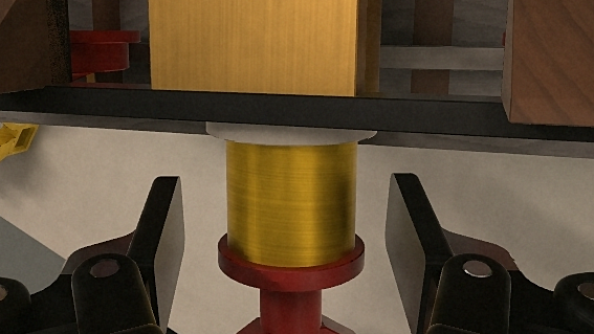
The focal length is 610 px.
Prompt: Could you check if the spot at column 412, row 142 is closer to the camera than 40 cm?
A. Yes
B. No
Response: A

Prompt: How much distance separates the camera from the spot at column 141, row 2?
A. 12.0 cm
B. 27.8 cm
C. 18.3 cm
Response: C

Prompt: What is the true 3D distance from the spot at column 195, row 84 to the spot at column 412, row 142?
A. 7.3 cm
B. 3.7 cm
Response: A

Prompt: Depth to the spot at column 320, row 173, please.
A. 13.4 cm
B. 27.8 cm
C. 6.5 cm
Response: A

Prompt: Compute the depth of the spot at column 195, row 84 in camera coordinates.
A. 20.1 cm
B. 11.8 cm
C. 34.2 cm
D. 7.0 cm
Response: B

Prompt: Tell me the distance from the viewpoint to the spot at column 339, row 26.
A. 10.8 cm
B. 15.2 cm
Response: A

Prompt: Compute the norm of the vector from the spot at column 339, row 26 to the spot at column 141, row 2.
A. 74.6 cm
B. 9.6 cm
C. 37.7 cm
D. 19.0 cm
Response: B

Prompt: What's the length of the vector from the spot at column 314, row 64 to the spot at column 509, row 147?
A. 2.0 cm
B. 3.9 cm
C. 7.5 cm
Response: C

